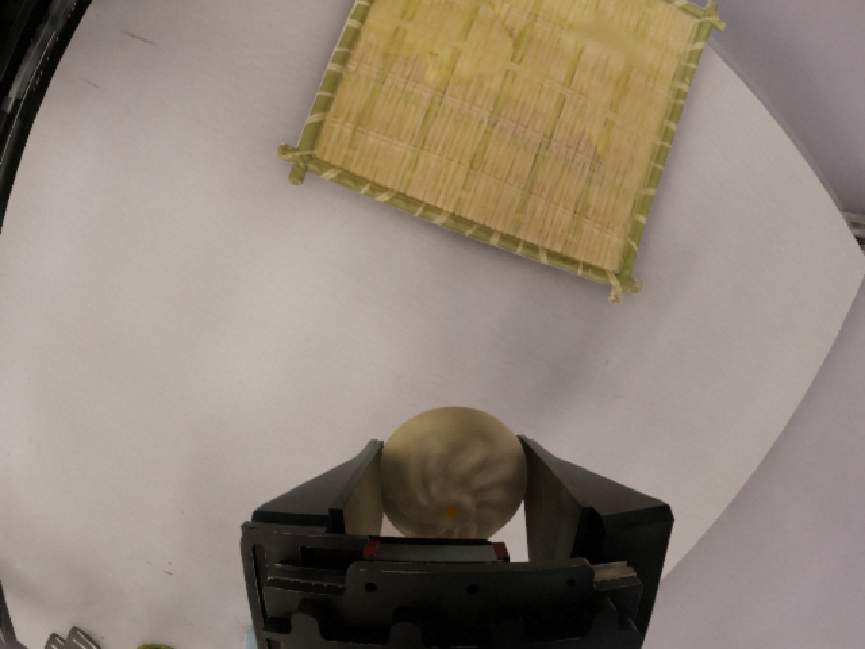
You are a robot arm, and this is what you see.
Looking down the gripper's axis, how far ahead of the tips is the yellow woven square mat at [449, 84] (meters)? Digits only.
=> 0.048
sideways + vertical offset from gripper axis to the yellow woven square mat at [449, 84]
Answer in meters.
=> 0.002 to the right; 0.204 up
